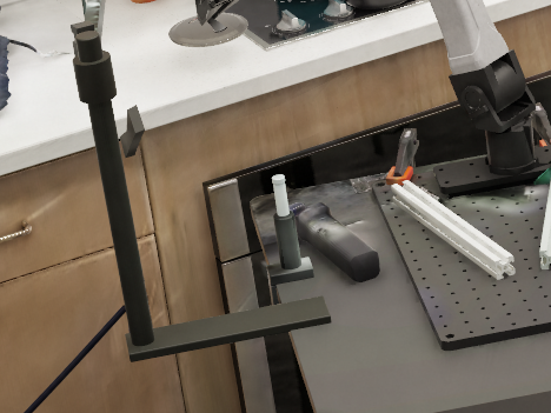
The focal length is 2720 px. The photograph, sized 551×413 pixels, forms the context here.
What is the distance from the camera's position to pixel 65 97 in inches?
148.41

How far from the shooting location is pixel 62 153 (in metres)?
3.661

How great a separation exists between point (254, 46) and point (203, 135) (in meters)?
0.165

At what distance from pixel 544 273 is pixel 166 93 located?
2.308ft

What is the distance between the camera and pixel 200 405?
3916mm

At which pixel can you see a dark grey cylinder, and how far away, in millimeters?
[317,231], 3405 millimeters

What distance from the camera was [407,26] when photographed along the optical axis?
3.827 metres

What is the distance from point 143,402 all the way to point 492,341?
848 mm

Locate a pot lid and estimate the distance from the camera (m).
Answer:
(213, 28), 3.774 m

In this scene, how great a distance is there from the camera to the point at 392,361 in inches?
123.96

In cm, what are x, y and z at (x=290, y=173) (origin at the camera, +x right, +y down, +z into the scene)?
(2.1, -4.6, 381.4)

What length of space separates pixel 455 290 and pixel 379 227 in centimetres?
23.2

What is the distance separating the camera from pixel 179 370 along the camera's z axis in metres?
3.880

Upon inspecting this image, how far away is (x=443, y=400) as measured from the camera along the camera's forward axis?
3054 mm

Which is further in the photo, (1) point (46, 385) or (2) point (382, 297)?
(1) point (46, 385)

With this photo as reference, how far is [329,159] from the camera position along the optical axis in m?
3.833

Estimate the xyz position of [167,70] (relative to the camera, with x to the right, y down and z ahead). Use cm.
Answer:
(-15.1, -19.1, 380.6)
